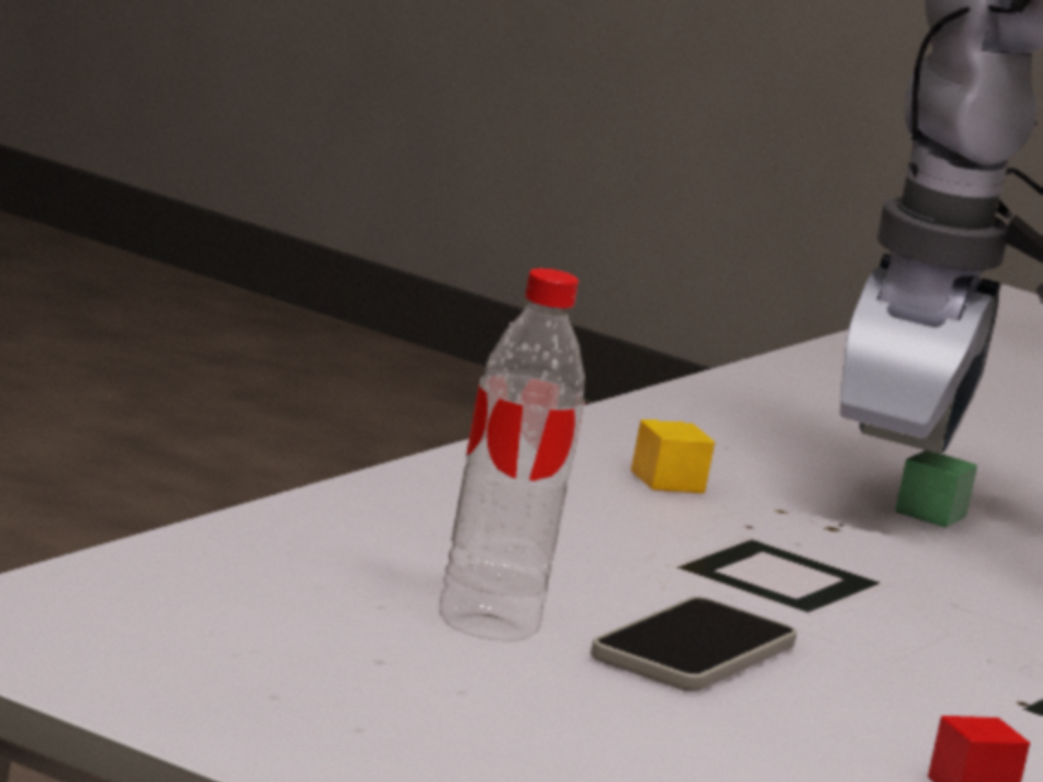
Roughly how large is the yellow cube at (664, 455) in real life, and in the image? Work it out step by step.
Real span ~ 5.4 cm
Edge pixels: (635, 450), (709, 464)
Apparent span = sqrt((709 - 635)**2 + (464 - 450)**2) = 75 px
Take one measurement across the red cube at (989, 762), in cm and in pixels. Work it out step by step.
Real span ~ 5.5 cm
Edge pixels: (932, 750), (1024, 770)
Apparent span = sqrt((1024 - 932)**2 + (770 - 750)**2) = 94 px
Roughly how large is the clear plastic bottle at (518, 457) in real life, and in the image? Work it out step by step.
Real span ~ 20.6 cm
Edge pixels: (483, 638), (548, 307)
Apparent span = sqrt((548 - 483)**2 + (638 - 307)**2) = 337 px
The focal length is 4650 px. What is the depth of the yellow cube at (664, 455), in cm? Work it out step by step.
Depth = focal length * real span / apparent span = 4650 * 5.4 / 75 = 334.8 cm
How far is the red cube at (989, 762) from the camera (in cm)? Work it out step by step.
Depth = focal length * real span / apparent span = 4650 * 5.5 / 94 = 272.1 cm
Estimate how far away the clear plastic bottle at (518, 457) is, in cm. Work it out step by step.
Depth = focal length * real span / apparent span = 4650 * 20.6 / 337 = 284.2 cm
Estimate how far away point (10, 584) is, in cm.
277.1
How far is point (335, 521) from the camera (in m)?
3.00
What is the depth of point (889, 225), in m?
3.16
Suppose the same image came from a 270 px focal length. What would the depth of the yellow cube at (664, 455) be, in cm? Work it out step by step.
Depth = focal length * real span / apparent span = 270 * 5.4 / 75 = 19.4 cm
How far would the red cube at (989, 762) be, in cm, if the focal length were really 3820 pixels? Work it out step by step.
Depth = focal length * real span / apparent span = 3820 * 5.5 / 94 = 223.5 cm
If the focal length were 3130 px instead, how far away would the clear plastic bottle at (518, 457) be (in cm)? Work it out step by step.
Depth = focal length * real span / apparent span = 3130 * 20.6 / 337 = 191.3 cm
